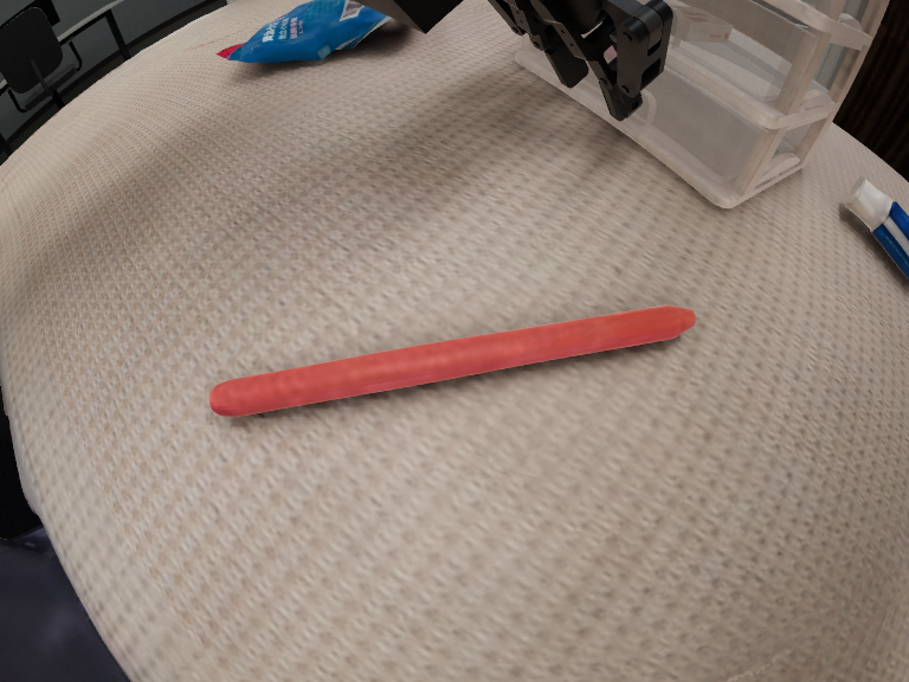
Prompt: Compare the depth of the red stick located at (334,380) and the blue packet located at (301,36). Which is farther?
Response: The blue packet.

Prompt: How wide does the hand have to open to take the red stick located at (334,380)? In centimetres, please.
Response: 1.4 cm.

